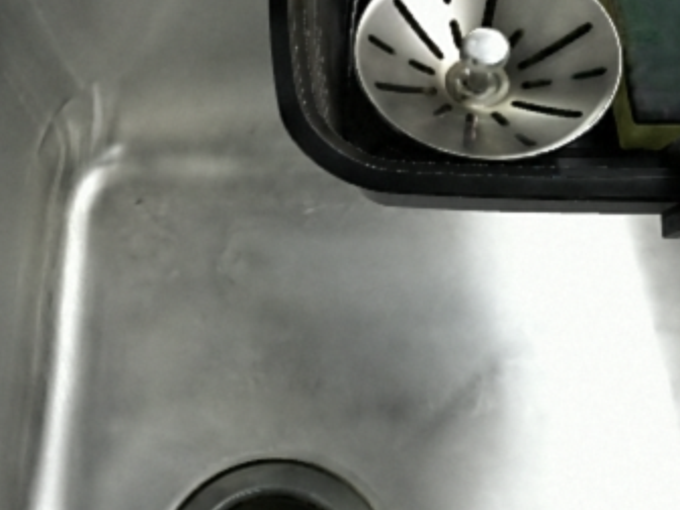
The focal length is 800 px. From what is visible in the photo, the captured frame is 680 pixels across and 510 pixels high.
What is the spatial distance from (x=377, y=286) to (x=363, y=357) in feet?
0.135

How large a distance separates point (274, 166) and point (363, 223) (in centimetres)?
6.3

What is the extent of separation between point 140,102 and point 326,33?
20.7 centimetres

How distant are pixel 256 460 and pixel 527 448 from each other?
0.133 metres

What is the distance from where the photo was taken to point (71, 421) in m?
0.391

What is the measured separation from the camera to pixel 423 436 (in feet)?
1.310

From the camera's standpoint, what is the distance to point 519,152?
0.796ft

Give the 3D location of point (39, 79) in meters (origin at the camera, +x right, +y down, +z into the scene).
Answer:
(-0.155, -0.090, 0.401)

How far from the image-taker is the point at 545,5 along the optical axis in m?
0.274

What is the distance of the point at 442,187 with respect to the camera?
0.205m

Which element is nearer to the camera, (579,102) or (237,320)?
(579,102)

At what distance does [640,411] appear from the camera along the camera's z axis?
406 mm

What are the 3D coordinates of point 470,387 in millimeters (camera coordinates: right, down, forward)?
(65, 67, 410)

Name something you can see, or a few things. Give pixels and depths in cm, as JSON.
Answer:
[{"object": "sink strainer", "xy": [529, 59], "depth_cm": 27.3}]

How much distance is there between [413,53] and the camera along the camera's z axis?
27.2cm

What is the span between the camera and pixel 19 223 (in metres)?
0.400

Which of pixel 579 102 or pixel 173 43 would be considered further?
pixel 173 43
